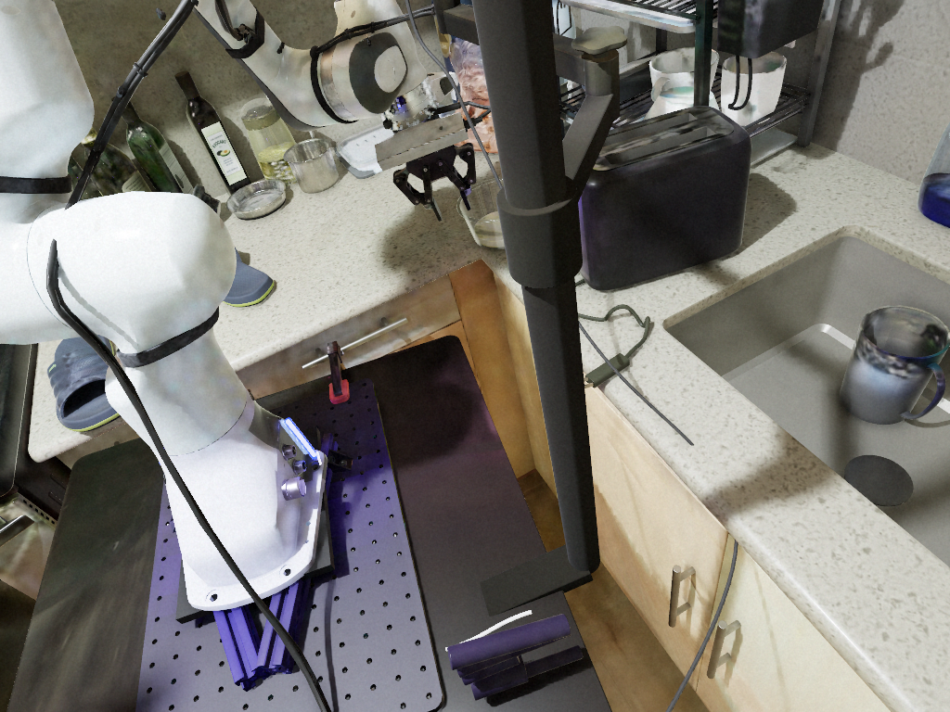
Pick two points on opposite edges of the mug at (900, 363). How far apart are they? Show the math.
Physical span ≈ 17.9 cm
Edges: (882, 424), (917, 307)
Apparent span = √((917 - 882)² + (424 - 307)²) = 122 px
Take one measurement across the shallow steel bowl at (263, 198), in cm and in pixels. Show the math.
Physical span ≈ 12.5 cm
Edges: (228, 210), (284, 191)
Apparent span = √((284 - 228)² + (210 - 191)²) = 59 px
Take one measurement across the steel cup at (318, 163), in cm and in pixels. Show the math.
Physical span ≈ 9.1 cm
Edges: (293, 172), (333, 159)
Apparent span = √((333 - 293)² + (172 - 159)²) = 42 px
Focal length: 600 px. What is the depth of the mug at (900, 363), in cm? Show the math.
Distance from the camera = focal length × physical span / apparent span = 600 × 17.9 / 122 = 88.0 cm
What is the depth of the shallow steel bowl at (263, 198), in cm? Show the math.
Distance from the camera = focal length × physical span / apparent span = 600 × 12.5 / 59 = 127.1 cm
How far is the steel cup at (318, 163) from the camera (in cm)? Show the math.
Distance from the camera = focal length × physical span / apparent span = 600 × 9.1 / 42 = 130.0 cm
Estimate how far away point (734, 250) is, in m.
0.907
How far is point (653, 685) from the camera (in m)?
1.303
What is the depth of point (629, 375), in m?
0.791
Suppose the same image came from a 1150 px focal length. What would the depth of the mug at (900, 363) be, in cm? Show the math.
Distance from the camera = focal length × physical span / apparent span = 1150 × 17.9 / 122 = 168.7 cm
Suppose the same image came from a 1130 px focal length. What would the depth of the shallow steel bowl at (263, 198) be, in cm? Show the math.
Distance from the camera = focal length × physical span / apparent span = 1130 × 12.5 / 59 = 239.4 cm
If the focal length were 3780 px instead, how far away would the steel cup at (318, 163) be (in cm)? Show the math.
Distance from the camera = focal length × physical span / apparent span = 3780 × 9.1 / 42 = 819.0 cm
